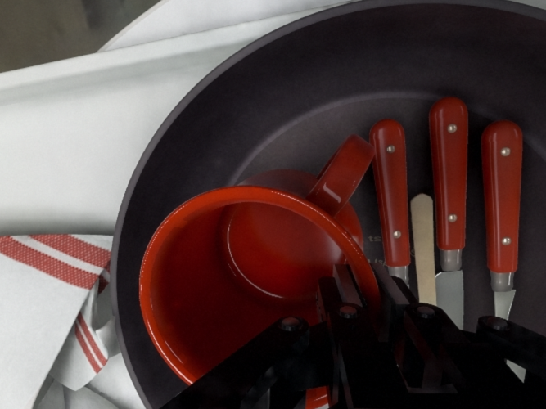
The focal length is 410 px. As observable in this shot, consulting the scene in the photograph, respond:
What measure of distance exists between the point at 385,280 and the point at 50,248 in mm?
210

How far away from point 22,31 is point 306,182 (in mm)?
1152

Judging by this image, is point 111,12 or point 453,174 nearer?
point 453,174

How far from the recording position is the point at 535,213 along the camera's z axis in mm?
235

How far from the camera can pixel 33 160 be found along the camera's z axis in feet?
0.93

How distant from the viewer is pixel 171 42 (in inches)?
8.88

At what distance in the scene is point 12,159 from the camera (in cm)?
28.6

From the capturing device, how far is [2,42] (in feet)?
3.42

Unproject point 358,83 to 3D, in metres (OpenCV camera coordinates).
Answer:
(0.048, -0.068, 0.228)

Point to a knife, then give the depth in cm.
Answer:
[450, 168], 22.5 cm

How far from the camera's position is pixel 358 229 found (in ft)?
0.64

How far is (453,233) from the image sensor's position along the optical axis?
0.768 feet

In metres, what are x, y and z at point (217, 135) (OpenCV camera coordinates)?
(-0.032, -0.040, 0.236)

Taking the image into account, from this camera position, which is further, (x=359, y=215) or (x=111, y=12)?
(x=111, y=12)

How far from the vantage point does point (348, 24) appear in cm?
18.7

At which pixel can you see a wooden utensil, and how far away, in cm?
(425,282), 24.7 cm

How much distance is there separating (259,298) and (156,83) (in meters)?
0.15

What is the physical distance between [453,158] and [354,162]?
98 millimetres

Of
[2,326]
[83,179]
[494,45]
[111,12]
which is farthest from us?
[111,12]
